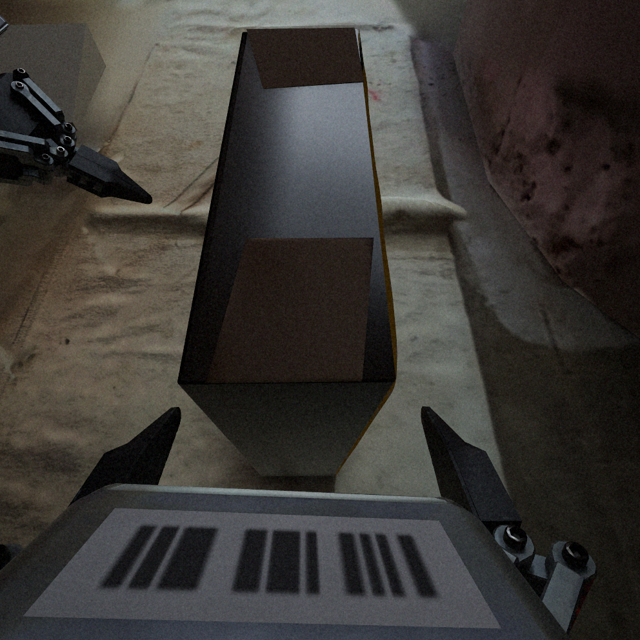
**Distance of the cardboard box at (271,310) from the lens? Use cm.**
17.3

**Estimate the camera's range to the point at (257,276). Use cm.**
18.2

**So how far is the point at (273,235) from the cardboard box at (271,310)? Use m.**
0.043

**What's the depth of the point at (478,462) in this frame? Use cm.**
12.6

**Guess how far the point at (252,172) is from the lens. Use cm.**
21.8

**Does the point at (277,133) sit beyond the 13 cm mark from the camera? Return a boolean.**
true

